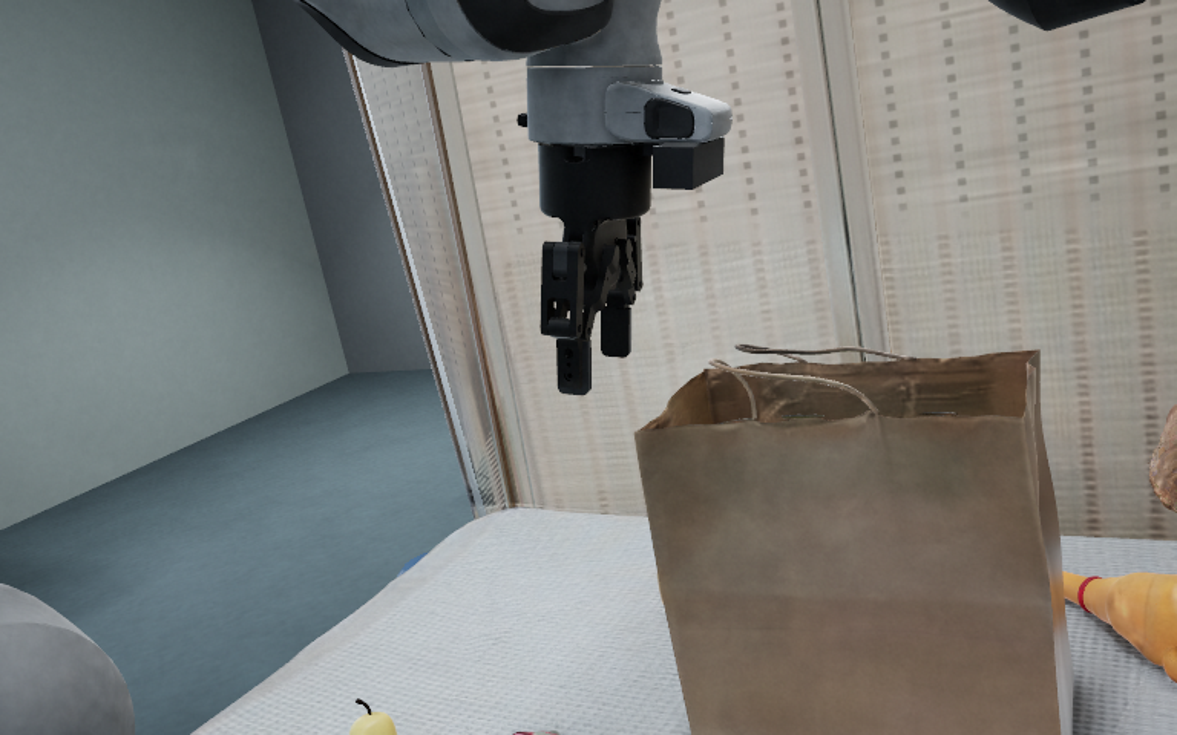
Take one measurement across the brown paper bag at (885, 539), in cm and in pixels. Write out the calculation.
Real span ≈ 30.1 cm
Edges: (651, 539), (1060, 539)
Span in pixels = 1060 − 651 = 409 px
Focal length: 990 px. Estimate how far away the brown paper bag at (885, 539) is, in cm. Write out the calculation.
Depth = focal length × real span ÷ span in pixels = 990 × 30.1 ÷ 409 = 72.9 cm
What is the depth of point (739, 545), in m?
0.74
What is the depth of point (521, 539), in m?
1.30
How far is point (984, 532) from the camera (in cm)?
65.2
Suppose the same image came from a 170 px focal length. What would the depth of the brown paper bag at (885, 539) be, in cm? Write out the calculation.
Depth = focal length × real span ÷ span in pixels = 170 × 30.1 ÷ 409 = 12.5 cm
